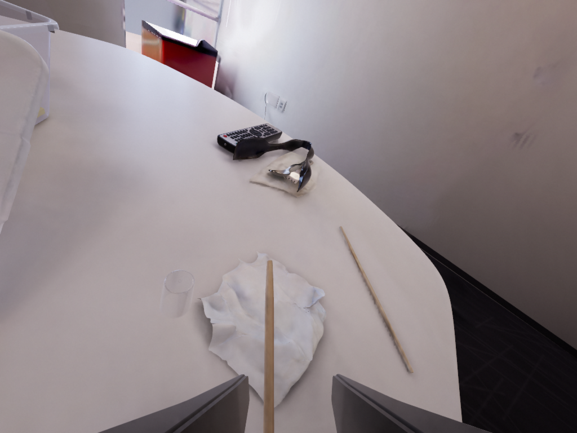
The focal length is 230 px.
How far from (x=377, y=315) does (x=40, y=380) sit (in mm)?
292

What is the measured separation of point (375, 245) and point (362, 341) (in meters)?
0.187

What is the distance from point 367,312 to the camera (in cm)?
27.1

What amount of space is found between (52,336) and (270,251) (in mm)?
193

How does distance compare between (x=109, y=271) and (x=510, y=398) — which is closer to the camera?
(x=109, y=271)

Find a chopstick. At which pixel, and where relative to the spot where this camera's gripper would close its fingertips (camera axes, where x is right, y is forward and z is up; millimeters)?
(267, 419), offset (-10, 23, -32)

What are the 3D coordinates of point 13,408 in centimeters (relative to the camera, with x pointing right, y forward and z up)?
(-15.0, 12.4, -10.5)

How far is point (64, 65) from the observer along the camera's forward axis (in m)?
0.452

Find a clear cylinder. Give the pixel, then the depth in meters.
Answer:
(178, 289), 0.169 meters

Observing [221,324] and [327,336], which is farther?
[327,336]

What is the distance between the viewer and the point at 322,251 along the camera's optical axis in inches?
12.80

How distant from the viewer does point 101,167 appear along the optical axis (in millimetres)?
284

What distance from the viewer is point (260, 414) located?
0.162 metres

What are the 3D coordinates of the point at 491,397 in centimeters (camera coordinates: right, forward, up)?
(103.9, 116.0, -92.7)

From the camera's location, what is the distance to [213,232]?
27.3 cm

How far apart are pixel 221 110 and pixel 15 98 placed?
492 millimetres

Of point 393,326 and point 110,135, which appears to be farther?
point 110,135

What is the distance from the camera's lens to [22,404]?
12.6 cm
